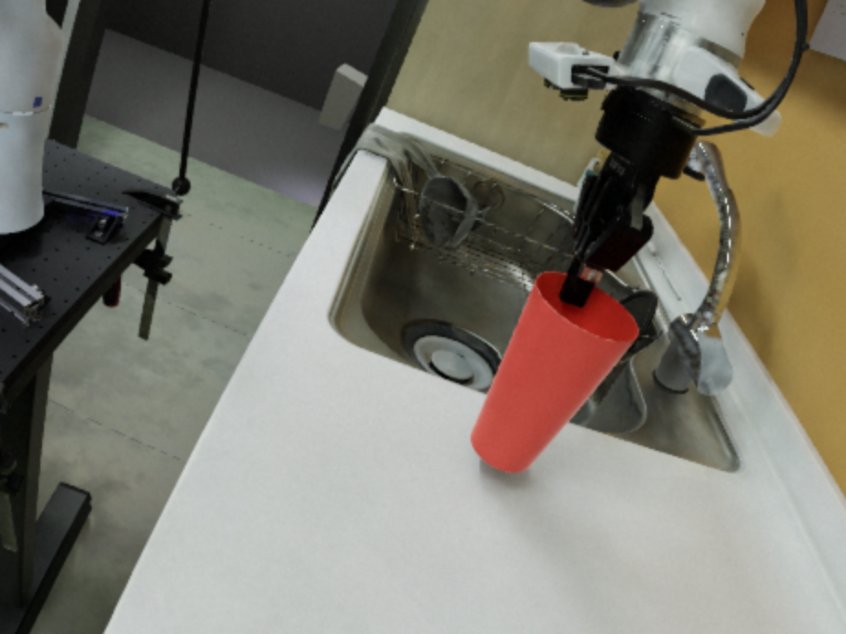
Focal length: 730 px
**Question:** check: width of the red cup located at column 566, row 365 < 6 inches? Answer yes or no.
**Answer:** Yes.

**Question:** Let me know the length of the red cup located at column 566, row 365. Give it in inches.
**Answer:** ~6.5 inches.

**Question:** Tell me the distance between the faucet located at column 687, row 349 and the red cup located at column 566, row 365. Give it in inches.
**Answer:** ~16.1 inches.

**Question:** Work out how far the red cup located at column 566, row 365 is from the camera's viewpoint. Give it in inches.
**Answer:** ~20.2 inches.

